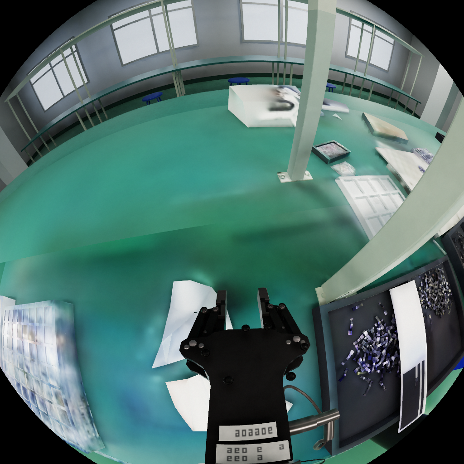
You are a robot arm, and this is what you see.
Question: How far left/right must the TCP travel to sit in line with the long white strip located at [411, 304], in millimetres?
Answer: It comes to 341 millimetres to the right.

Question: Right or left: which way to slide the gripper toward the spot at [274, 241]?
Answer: Right, I think.

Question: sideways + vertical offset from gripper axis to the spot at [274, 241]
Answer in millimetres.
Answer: It's 72 millimetres to the right and 31 millimetres down in the gripper's frame.

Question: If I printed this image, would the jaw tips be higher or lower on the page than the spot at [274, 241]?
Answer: In the image, the jaw tips appear lower than the spot at [274, 241].

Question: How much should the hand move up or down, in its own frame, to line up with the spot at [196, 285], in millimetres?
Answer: Shift 86 millimetres down.

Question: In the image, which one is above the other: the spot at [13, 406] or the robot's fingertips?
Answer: In the image, the robot's fingertips are above the spot at [13, 406].

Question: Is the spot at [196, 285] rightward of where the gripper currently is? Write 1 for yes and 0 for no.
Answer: 0

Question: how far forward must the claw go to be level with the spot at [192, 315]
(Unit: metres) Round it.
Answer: 0.07 metres along the approach axis.

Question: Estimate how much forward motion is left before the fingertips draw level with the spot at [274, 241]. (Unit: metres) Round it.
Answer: About 0.19 metres along the axis.

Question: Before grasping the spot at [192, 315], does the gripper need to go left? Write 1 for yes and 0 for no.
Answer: 1

